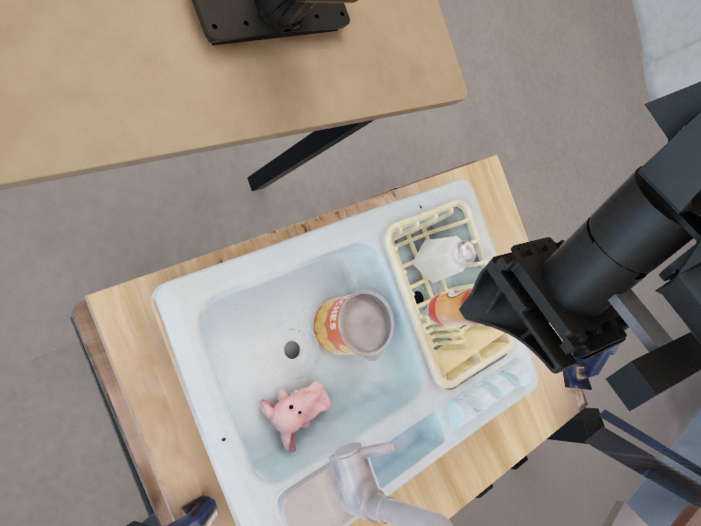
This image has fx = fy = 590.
The real-world distance between the white shaker at pixel (440, 253) and the pink stuffed toy at pixel (288, 405) is approximately 23.7 cm.
Of the pink stuffed toy at pixel (288, 405) and the white shaker at pixel (440, 253), the more distant from the viewpoint is the white shaker.
The estimated depth of the grey faucet handle at pixel (355, 446) from the camera is 50.9 cm.
From the viewpoint of this photo, the yellow dish rack at pixel (461, 360) is 64.2 cm away.
In this image, the depth of the surface at (431, 390) is roughly 61.9 cm.
The scene depth at the surface at (331, 322) is 58.4 cm.
Measured from the camera, the surface at (409, 110) is 82.5 cm away.
